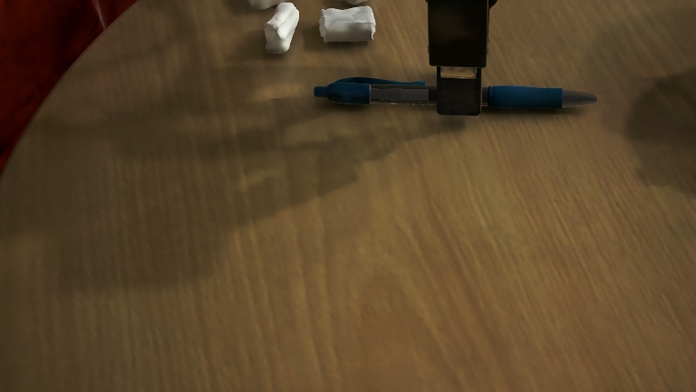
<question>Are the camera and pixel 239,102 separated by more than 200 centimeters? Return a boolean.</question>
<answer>False</answer>
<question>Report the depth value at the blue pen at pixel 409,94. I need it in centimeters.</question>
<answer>Approximately 100.8 centimeters</answer>
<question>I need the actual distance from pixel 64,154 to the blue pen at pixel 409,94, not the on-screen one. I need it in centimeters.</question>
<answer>Approximately 17.2 centimeters</answer>
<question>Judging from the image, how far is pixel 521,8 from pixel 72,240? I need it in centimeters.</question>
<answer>Approximately 29.4 centimeters</answer>
